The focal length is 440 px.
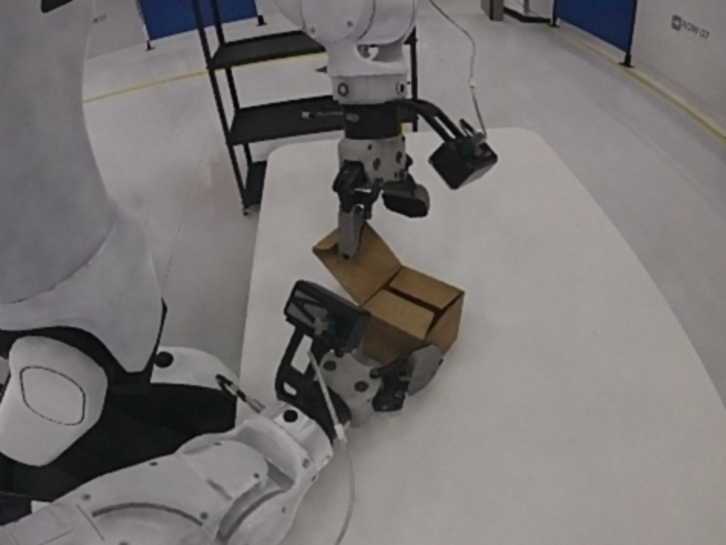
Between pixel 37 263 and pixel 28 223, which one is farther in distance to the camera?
pixel 37 263

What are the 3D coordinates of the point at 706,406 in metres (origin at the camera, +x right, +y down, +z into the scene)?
(0.434, 0.167, 0.413)

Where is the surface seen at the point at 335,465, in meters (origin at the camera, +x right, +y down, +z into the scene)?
(-0.025, 0.195, 0.412)

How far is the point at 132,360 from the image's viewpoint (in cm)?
48.2

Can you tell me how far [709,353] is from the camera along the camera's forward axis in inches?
48.80

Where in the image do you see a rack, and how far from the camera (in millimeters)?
(263,129), 1769 millimeters

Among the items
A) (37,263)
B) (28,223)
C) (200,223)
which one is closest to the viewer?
(28,223)

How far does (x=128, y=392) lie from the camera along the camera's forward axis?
0.521 m

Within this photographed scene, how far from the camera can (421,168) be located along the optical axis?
0.802 m

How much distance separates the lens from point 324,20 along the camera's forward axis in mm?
346

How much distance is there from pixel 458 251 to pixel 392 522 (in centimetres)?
39.2

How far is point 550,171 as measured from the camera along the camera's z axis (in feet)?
2.572

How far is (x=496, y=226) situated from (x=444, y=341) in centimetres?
27.0

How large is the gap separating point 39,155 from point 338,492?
42.2 cm

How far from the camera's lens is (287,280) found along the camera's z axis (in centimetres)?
60.5

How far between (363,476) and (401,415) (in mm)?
80

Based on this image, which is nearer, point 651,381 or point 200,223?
point 651,381

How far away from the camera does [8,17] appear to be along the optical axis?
18.9cm
